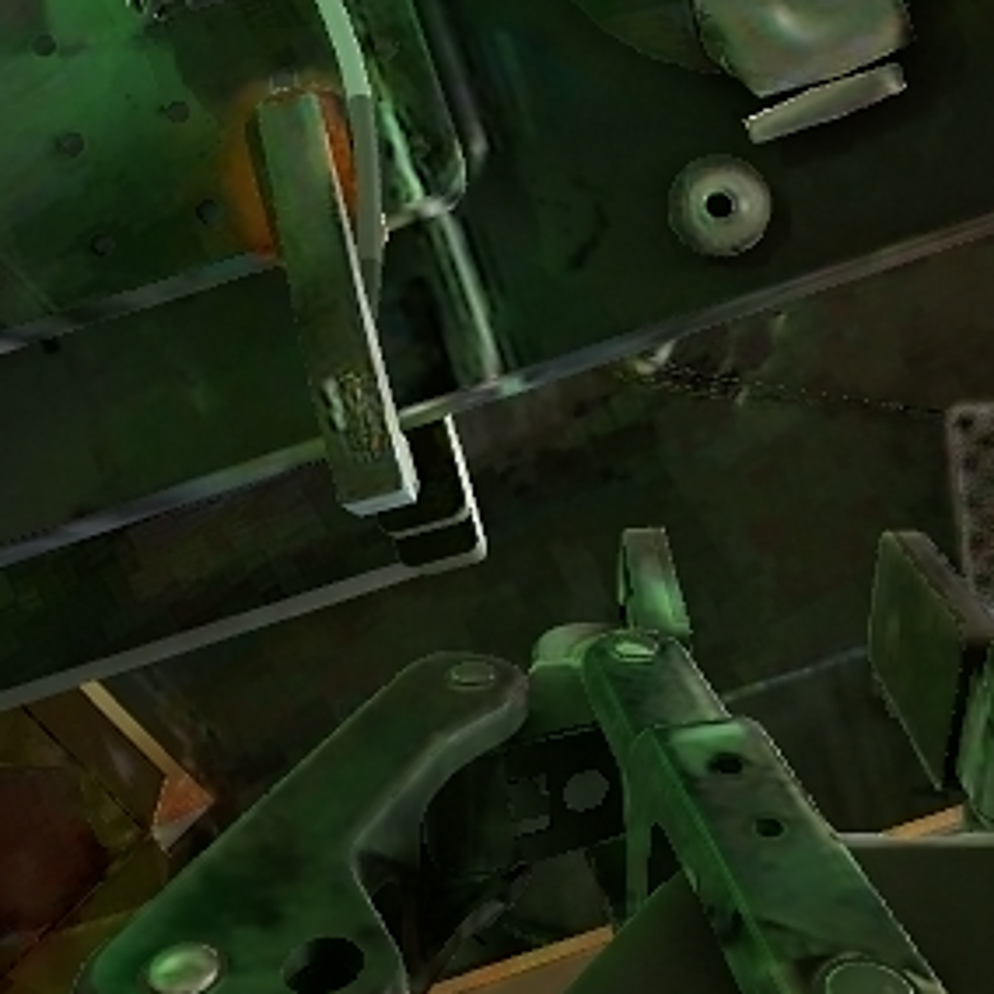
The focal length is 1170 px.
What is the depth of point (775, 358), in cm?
119.2
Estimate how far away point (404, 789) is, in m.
0.107
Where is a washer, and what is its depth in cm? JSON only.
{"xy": [719, 232], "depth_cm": 27.8}
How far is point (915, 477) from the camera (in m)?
1.177
